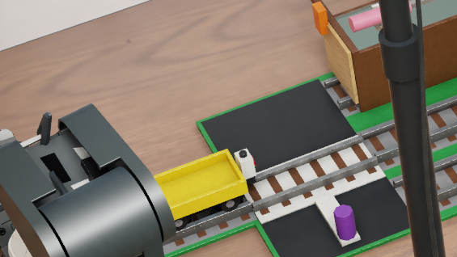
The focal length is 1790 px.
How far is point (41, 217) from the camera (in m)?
1.22
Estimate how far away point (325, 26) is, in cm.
191.3
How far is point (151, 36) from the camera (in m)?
2.09
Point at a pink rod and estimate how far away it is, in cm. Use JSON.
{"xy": [372, 17], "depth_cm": 187.2}
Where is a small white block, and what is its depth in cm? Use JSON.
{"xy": [247, 163], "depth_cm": 181.1}
